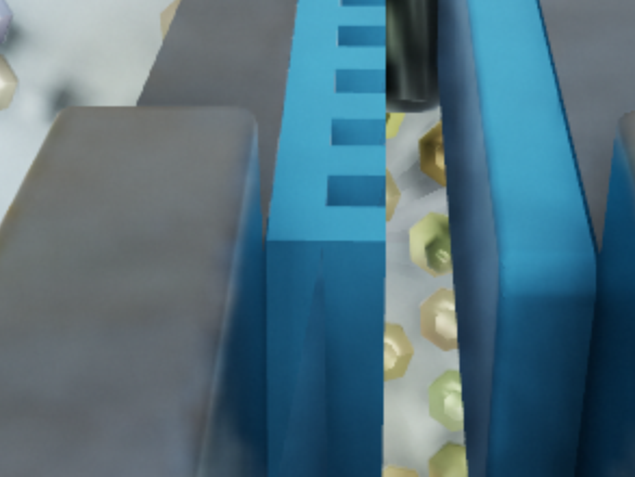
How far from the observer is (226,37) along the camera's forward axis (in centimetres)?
5.4

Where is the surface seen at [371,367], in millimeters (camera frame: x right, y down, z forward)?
(2, 4, 46)

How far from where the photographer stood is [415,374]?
115 millimetres

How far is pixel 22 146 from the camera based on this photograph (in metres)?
0.111

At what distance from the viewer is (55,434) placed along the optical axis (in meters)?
0.027

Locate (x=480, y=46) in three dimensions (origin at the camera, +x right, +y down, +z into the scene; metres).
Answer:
(0.007, -0.008, 0.054)

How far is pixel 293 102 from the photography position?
5.0 cm

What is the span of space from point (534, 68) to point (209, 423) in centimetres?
2.9

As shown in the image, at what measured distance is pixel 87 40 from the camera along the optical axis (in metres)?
0.109

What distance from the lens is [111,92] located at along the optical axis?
4.32 inches

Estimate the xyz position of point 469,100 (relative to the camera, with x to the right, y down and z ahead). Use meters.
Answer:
(0.006, -0.006, 0.056)

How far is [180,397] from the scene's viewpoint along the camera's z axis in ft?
0.092

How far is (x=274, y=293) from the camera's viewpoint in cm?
4.3
